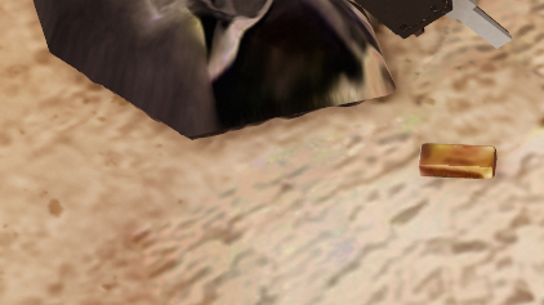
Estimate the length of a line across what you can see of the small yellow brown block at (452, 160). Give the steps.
Real size ≈ 5.4 cm
Opposite edges: (419, 159), (496, 162)
Size in pixels = √((496 - 419)² + (162 - 159)²) = 77 px
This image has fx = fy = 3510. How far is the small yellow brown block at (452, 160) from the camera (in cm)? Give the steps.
Distance from the camera = focal length · real size / size in pixels = 3510 · 5.4 / 77 = 246.2 cm
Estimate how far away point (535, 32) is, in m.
2.567
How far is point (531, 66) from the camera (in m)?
2.544
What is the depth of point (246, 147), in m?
2.515
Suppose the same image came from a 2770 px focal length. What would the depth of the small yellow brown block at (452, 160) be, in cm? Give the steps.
Distance from the camera = focal length · real size / size in pixels = 2770 · 5.4 / 77 = 194.3 cm
